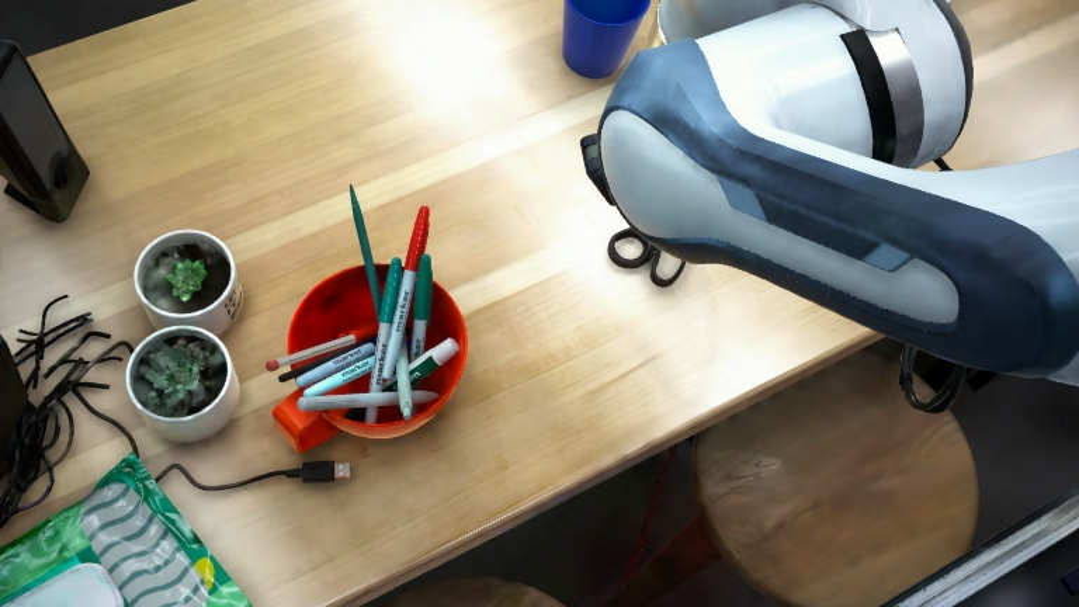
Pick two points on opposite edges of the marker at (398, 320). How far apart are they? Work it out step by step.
Actual size ≈ 8.8 cm
Edge pixels: (386, 379), (410, 271)
Size in pixels = √((410 − 386)² + (379 − 271)²) = 111 px
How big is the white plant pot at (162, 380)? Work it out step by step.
Actual size ≈ 9.4 cm
Edge pixels: (157, 331), (209, 436)
Size in pixels = √((209 − 157)² + (436 − 331)²) = 117 px
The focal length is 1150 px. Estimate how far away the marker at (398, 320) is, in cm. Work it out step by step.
Depth = focal length × actual size / size in pixels = 1150 × 8.8 / 111 = 91.2 cm
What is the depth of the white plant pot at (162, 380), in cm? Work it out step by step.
Depth = focal length × actual size / size in pixels = 1150 × 9.4 / 117 = 92.4 cm
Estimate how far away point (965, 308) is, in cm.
38.8
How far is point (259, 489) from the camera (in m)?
0.922
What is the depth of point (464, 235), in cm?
103.9
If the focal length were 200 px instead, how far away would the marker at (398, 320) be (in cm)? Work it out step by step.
Depth = focal length × actual size / size in pixels = 200 × 8.8 / 111 = 15.9 cm
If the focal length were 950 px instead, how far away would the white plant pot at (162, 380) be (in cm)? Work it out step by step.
Depth = focal length × actual size / size in pixels = 950 × 9.4 / 117 = 76.3 cm
